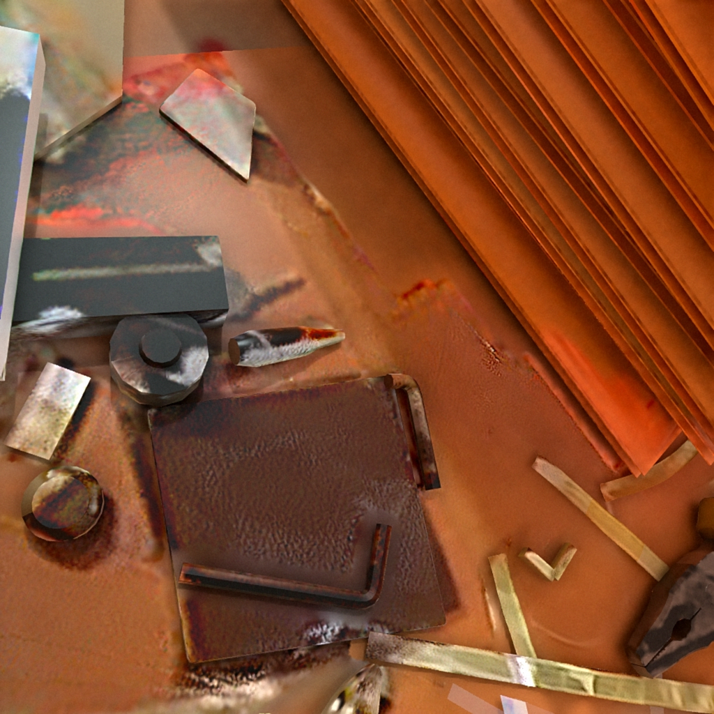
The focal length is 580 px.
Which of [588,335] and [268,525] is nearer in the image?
[268,525]

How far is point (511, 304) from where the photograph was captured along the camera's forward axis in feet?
0.860

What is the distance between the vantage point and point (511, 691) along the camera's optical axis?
8.65 inches

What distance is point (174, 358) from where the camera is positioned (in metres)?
0.192

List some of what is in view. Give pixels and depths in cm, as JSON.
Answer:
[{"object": "grey kite-shaped plate", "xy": [223, 108], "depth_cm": 24.6}, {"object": "dark hex key", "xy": [348, 596], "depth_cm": 20.1}, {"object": "pale yellow strips", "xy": [469, 664], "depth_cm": 21.3}, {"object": "small shiny round knob", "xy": [81, 499], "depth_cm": 17.7}, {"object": "dark rectangular bar", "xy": [127, 280], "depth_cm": 19.5}]

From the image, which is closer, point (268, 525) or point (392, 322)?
point (268, 525)

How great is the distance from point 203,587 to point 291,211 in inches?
5.89

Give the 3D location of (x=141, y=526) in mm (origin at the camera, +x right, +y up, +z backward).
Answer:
(-72, -56, -194)

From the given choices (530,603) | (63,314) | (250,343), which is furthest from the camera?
(530,603)

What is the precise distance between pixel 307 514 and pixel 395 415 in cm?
5.2

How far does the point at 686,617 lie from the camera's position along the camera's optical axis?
238mm

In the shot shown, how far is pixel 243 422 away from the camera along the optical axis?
21.2 cm

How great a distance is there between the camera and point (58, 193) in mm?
217

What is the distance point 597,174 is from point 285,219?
0.123 meters

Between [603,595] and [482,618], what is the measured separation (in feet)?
0.192

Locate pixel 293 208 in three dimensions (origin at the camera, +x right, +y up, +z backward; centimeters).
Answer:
(-2.7, 6.3, -24.8)

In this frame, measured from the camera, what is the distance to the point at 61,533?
0.174 metres

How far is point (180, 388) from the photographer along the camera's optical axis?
0.194 meters
